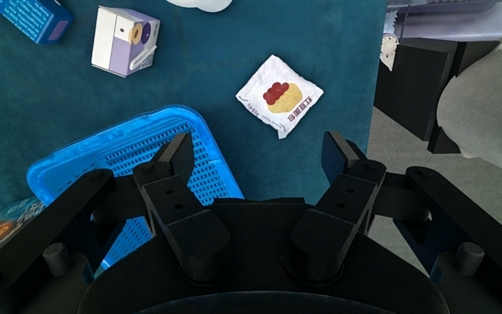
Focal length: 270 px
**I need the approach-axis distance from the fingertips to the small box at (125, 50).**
7.4 inches ahead.

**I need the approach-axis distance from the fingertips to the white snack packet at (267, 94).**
9.8 inches ahead.

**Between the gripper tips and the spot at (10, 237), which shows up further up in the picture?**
In the picture, the gripper tips appear further up.

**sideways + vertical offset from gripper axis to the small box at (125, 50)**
The gripper should go 6.0 inches left and 1.3 inches up.

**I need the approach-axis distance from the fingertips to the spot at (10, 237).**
5.7 inches ahead.

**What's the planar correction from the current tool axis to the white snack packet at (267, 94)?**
To line the gripper up with the white snack packet at (267, 94) in its own frame, it should move 0.7 inches right and 1.2 inches down.

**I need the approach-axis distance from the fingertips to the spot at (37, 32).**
9.2 inches ahead.

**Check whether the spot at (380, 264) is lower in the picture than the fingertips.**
Yes.

